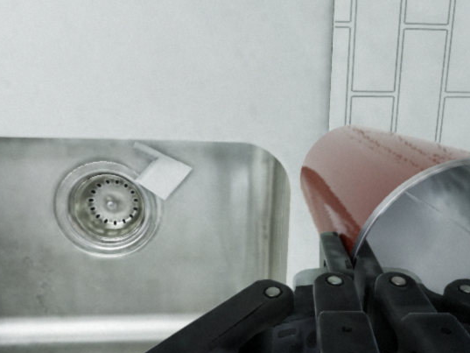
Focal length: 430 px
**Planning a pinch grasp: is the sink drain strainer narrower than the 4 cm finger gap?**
no

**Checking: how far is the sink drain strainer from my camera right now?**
51.7 cm

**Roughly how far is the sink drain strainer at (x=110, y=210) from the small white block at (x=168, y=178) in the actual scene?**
10.0 cm

